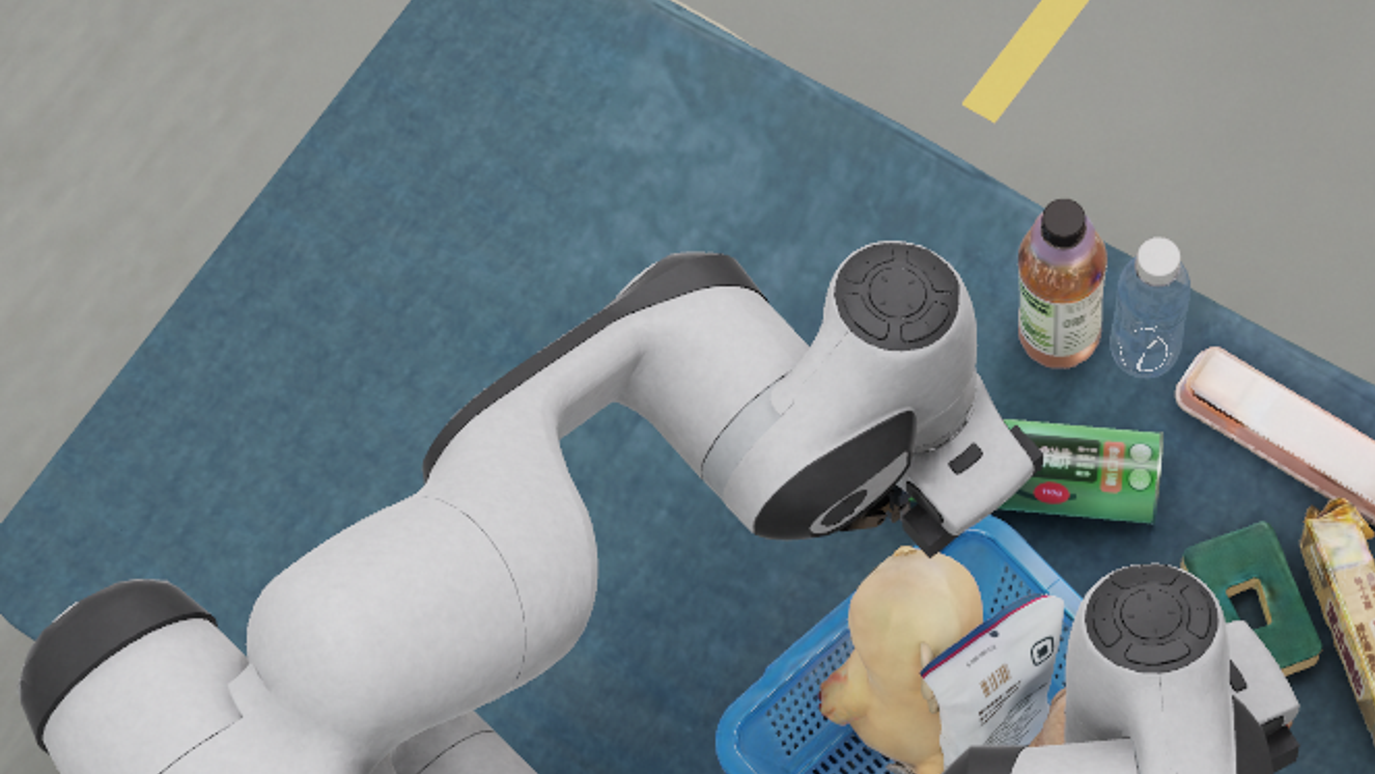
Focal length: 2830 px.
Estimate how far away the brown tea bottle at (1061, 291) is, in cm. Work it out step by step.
Real size ≈ 5.9 cm
Edges: (1020, 291), (1102, 291)
Size in the image = 1102 - 1020 = 82 px
Depth = focal length * real size / size in the image = 2830 * 5.9 / 82 = 203.6 cm
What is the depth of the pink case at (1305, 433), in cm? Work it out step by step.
Real size ≈ 5.5 cm
Edges: (1283, 472), (1321, 408)
Size in the image = sqrt((1321 - 1283)^2 + (472 - 408)^2) = 74 px
Depth = focal length * real size / size in the image = 2830 * 5.5 / 74 = 210.3 cm
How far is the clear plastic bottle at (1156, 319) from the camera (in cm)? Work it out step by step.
Real size ≈ 5.1 cm
Edges: (1113, 313), (1184, 323)
Size in the image = sqrt((1184 - 1113)^2 + (323 - 313)^2) = 72 px
Depth = focal length * real size / size in the image = 2830 * 5.1 / 72 = 200.5 cm
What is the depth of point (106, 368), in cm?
302.6
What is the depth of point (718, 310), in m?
1.58
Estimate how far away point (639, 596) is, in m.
2.11
